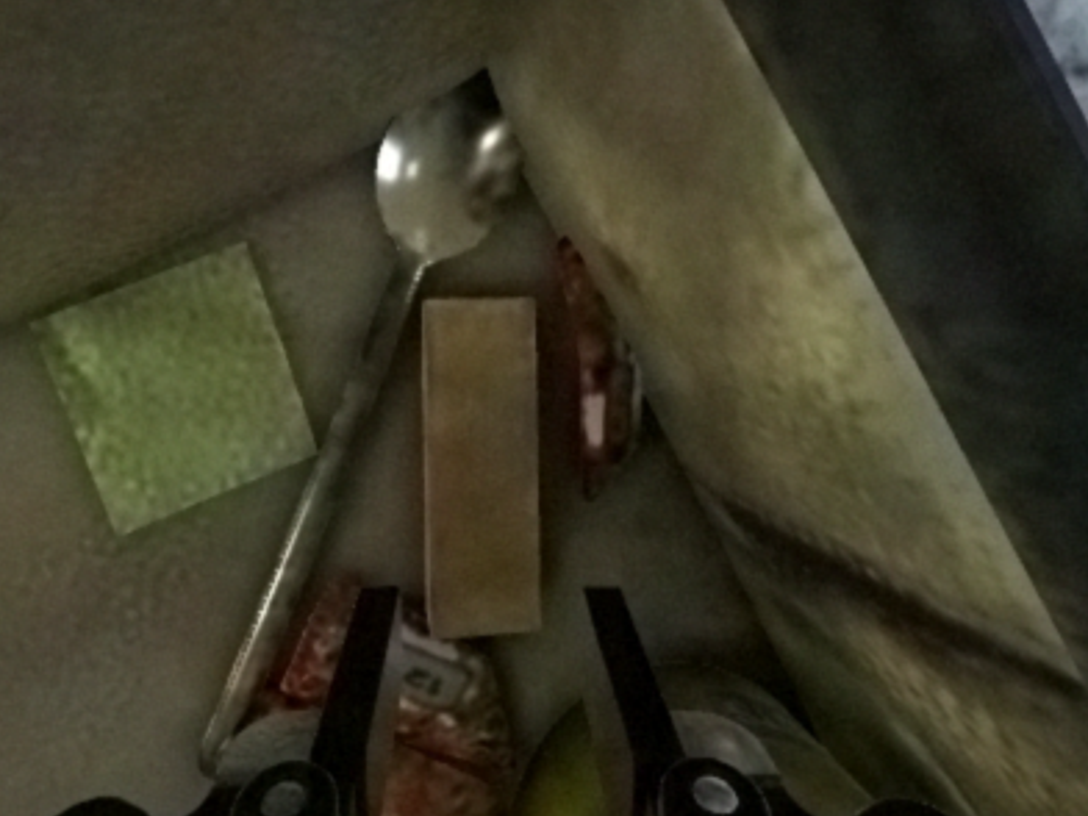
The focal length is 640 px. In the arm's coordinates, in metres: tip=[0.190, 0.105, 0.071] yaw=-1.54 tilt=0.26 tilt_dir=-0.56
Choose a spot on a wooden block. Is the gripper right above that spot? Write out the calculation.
Wooden block: pixel (467, 578)
Going straight down, the gripper lands at: (471, 583)
Error right in the picture ≈ -0.001 m
Error up in the picture ≈ 0.001 m
Picture right, in the arm's axes = (cos(yaw), sin(yaw)) = (cos(-1.54), sin(-1.54)) = (0.031, -1.000)
Picture up, in the arm's axes = (-sin(yaw), cos(yaw)) = (1.000, 0.031)
Move = error right × picture right + error up × picture up = -0.001 × (0.031, -1.000) + 0.001 × (1.000, 0.031) = (0.001, 0.001) m
Goal = tip + move = (0.190, 0.105) + (0.001, 0.001) = (0.191, 0.106) m
Length of the move = √(0.001² + 0.001²) = 0.001 m
Lined up (within 0.02 m)? 0.001 < 0.02, so yes
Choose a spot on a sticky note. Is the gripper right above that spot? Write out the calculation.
Sticky note: pixel (212, 414)
Going straight down, the gripper lands at: (471, 583)
Error right in the picture ≈ -0.057 m
Error up in the picture ≈ 0.036 m
Picture right, in the arm's axes = (cos(yaw), sin(yaw)) = (cos(-1.54), sin(-1.54)) = (0.031, -1.000)
Picture up, in the arm's axes = (-sin(yaw), cos(yaw)) = (1.000, 0.031)
Move = error right × picture right + error up × picture up = -0.057 × (0.031, -1.000) + 0.036 × (1.000, 0.031) = (0.034, 0.058) m
Goal = tip + move = (0.190, 0.105) + (0.034, 0.058) = (0.224, 0.163) m
Length of the move = √(0.034² + 0.058²) = 0.067 m
Lined up (within 0.02 m)? 0.067 ≥ 0.02, so no
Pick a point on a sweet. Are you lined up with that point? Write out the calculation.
Sweet: pixel (609, 420)
Going straight down, the gripper lands at: (471, 583)
Error right in the picture ≈ 0.034 m
Error up in the picture ≈ 0.034 m
Picture right, in the arm's axes = (cos(yaw), sin(yaw)) = (cos(-1.54), sin(-1.54)) = (0.031, -1.000)
Picture up, in the arm's axes = (-sin(yaw), cos(yaw)) = (1.000, 0.031)
Move = error right × picture right + error up × picture up = 0.034 × (0.031, -1.000) + 0.034 × (1.000, 0.031) = (0.035, -0.033) m
Goal = tip + move = (0.190, 0.105) + (0.035, -0.033) = (0.225, 0.072) m
Length of the move = √(0.035² + (-0.033)²) = 0.048 m
Lined up (within 0.02 m)? 0.048 ≥ 0.02, so no
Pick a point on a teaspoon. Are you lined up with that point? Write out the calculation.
Teaspoon: pixel (434, 159)
Going straight down, the gripper lands at: (471, 583)
Error right in the picture ≈ -0.007 m
Error up in the picture ≈ 0.095 m
Picture right, in the arm's axes = (cos(yaw), sin(yaw)) = (cos(-1.54), sin(-1.54)) = (0.031, -1.000)
Picture up, in the arm's axes = (-sin(yaw), cos(yaw)) = (1.000, 0.031)
Move = error right × picture right + error up × picture up = -0.007 × (0.031, -1.000) + 0.095 × (1.000, 0.031) = (0.095, 0.010) m
Goal = tip + move = (0.190, 0.105) + (0.095, 0.010) = (0.285, 0.115) m
Length of the move = √(0.095² + 0.010²) = 0.096 m
Lined up (within 0.02 m)? 0.096 ≥ 0.02, so no
